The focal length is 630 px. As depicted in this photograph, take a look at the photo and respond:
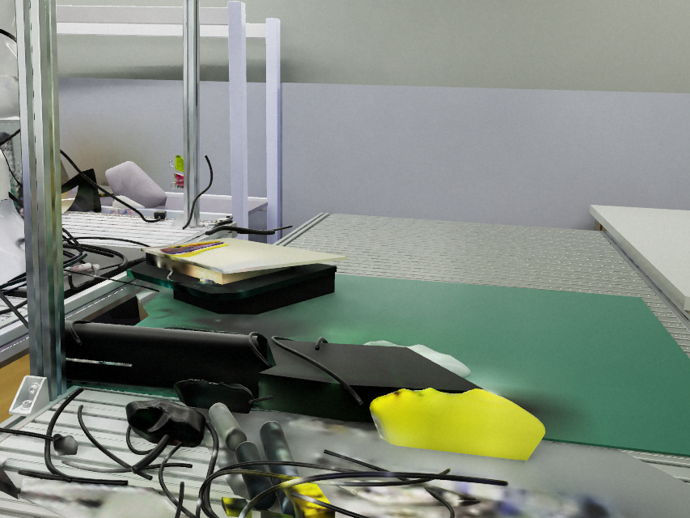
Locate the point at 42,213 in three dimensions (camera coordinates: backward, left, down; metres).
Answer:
(-0.734, 0.349, -0.053)

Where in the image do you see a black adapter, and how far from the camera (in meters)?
[175,415], 0.706 meters

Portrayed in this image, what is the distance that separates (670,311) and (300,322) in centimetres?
71.2

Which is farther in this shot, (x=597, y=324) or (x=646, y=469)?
(x=597, y=324)

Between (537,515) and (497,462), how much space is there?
0.299 ft

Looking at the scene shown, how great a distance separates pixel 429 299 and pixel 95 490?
29.44 inches

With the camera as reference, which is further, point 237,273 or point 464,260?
point 464,260

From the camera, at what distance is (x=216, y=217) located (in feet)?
8.013

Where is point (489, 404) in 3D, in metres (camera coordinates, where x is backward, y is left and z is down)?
(-0.675, -0.157, 0.157)

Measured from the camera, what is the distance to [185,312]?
1.114 m

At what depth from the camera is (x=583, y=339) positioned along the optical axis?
102.5 cm

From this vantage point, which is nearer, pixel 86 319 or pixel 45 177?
pixel 45 177

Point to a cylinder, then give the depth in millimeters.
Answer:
(228, 427), 673 millimeters

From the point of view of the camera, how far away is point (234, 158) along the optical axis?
236.5 centimetres

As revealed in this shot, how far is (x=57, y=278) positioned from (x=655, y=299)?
109.9 centimetres

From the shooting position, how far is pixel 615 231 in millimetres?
1997

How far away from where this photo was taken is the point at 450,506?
574mm

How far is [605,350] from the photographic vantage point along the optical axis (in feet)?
3.210

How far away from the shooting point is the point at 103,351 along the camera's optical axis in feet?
2.691
